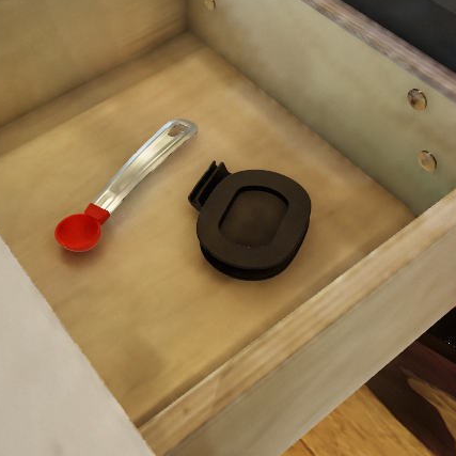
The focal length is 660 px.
Q1. To pick up the black lid, how wide is it across (cm)? Roughly is fine.
A1. approx. 6 centimetres

Q2. Please estimate how far the black lid near [257, 231] lies from the measuring spoon near [69, 233]. [cm] Roughly is fine.
A2. approx. 10 centimetres

